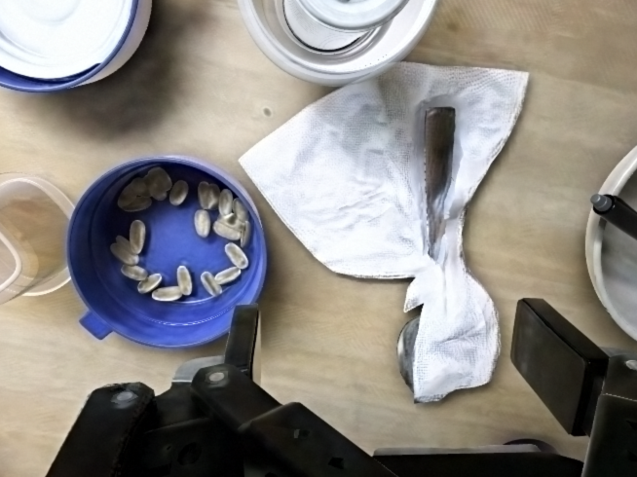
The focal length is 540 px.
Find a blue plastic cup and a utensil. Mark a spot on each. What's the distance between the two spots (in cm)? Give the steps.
Blue plastic cup: at (110, 299), depth ≈ 31.6 cm
Utensil: at (434, 185), depth ≈ 31.5 cm
Gap across the image ≈ 20.0 cm
Depth gap = 31.6 - 31.5 = 0.1 cm
Total distance = √(gap across the image² + depth gap²) = √(20.0² + 0.1²) = 20.0 cm
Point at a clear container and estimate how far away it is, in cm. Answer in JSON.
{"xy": [9, 233], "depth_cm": 27.0}
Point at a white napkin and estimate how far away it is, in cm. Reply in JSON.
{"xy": [379, 227], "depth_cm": 33.1}
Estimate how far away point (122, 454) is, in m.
0.095
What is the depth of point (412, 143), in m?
0.313
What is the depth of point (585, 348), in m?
0.130
